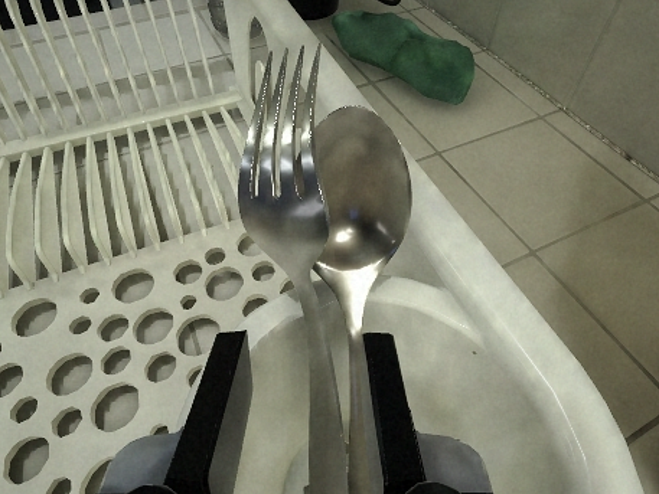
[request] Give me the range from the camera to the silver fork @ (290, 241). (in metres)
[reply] 0.128 m
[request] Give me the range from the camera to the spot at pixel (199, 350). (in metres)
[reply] 0.256 m
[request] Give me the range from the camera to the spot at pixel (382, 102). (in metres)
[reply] 0.394 m
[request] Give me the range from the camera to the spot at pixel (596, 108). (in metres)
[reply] 0.361 m
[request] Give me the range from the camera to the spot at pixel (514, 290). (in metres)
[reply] 0.146 m
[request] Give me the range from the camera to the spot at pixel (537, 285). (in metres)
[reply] 0.281 m
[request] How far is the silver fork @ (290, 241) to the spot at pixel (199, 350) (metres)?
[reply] 0.155 m
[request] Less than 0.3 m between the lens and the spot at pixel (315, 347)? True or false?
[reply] True
